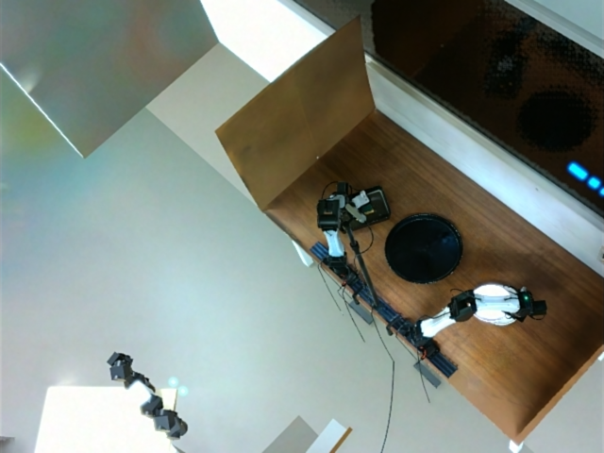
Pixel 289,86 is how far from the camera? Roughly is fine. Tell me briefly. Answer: The camera sees pixel 289,86 at a depth of 3.3 m.
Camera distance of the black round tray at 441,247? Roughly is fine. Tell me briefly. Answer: The black round tray at 441,247 appears at a camera distance of 3.5 m.
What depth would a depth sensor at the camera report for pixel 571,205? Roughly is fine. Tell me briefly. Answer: Looking through the camera, pixel 571,205 is about 3.1 m away.
